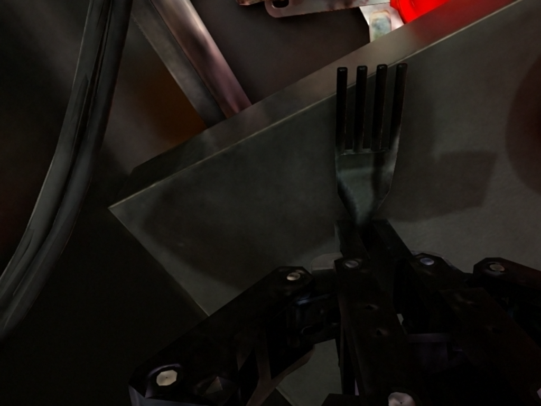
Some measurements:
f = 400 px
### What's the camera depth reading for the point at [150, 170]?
20.0 centimetres

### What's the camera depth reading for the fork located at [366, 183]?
15.2 centimetres

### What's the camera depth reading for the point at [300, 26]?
27.0 centimetres

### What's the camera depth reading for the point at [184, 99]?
33.5 centimetres

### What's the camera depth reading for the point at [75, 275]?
15.8 centimetres

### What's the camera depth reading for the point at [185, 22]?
23.4 centimetres

